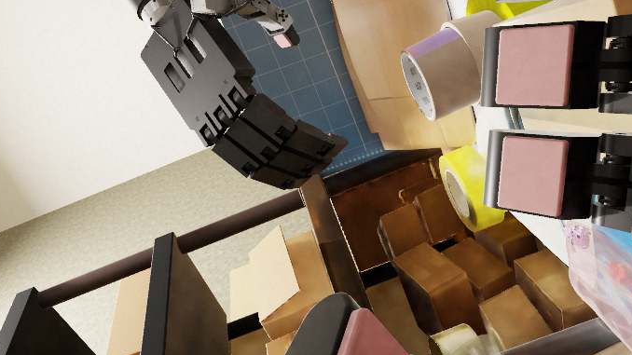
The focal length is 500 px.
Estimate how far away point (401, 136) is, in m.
0.913
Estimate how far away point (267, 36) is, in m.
0.891
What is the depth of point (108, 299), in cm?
151.5
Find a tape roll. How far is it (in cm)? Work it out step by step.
Location: (442, 62)
Edge pixels: (426, 38), (458, 110)
Size in pixels = sqrt((458 - 426)**2 + (110 - 38)**2) = 79 px
Actual size ~ 8.2 cm
Depth = focal length * actual size / size in pixels = 500 * 8.2 / 79 = 51.9 cm
